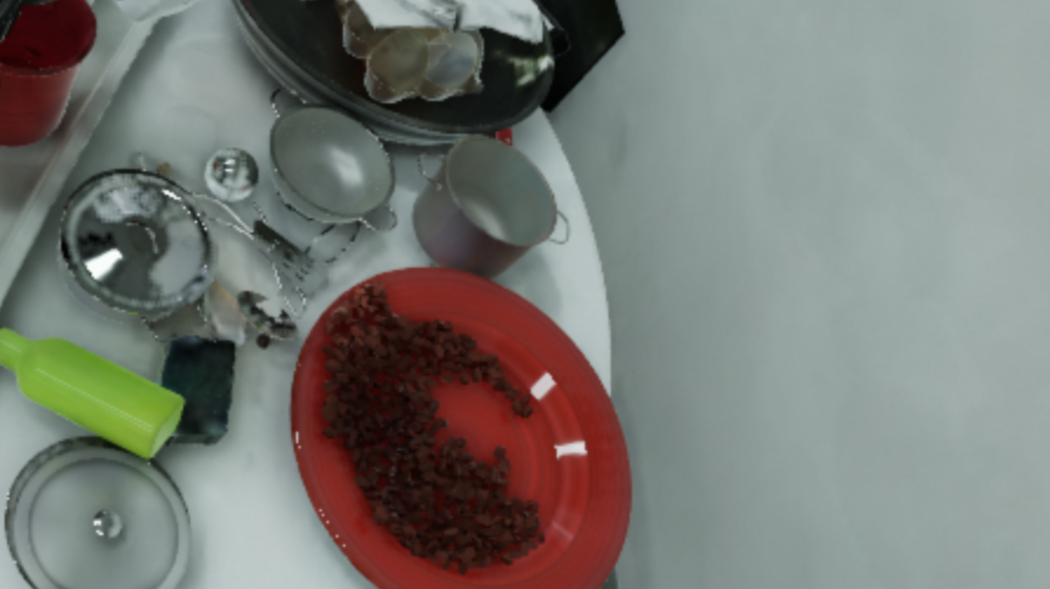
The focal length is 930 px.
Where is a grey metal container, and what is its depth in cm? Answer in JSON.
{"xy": [487, 177], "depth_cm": 72.8}
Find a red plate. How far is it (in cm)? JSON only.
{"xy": [567, 402], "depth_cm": 67.3}
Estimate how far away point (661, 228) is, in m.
0.89
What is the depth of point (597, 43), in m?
1.04
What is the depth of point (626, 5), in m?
1.01
